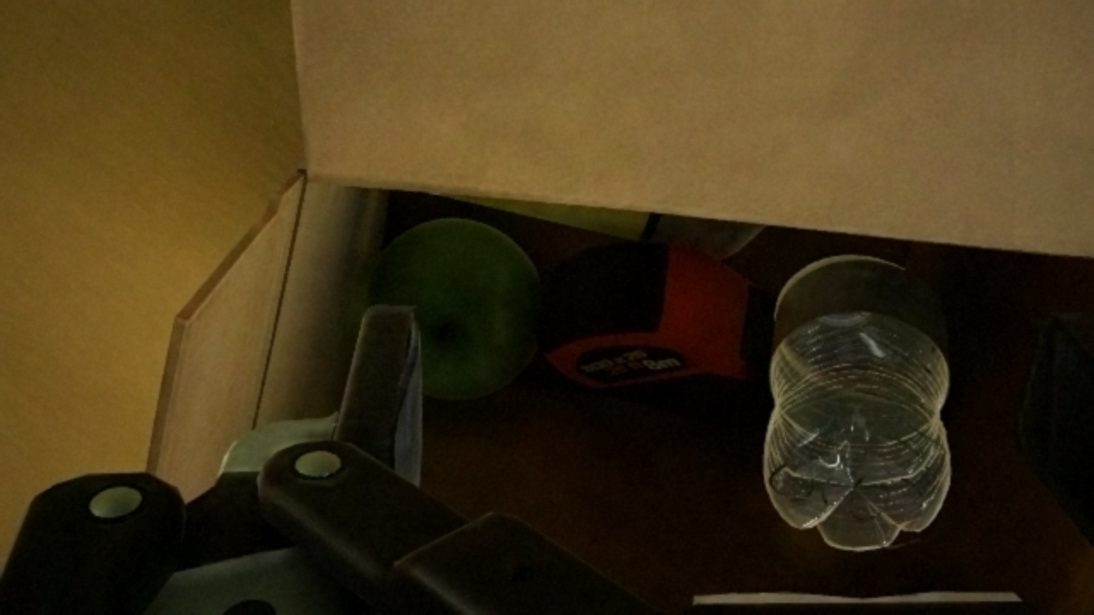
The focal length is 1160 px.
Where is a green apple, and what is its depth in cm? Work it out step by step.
Position in the image: (450, 286)
Endpoints: (406, 231), (514, 377)
Size in the image = sqrt((514 - 406)^2 + (377 - 231)^2) = 182 px
Actual size: about 7.3 cm
Distance from the camera = focal length * actual size / size in the image = 1160 * 7.3 / 182 = 46.5 cm
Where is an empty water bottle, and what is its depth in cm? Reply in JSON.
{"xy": [846, 453], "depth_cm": 37.8}
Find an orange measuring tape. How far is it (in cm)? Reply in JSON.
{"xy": [636, 349], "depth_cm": 44.8}
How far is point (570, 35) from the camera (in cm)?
23.4
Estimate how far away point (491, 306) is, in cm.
45.5
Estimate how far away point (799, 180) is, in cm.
26.1
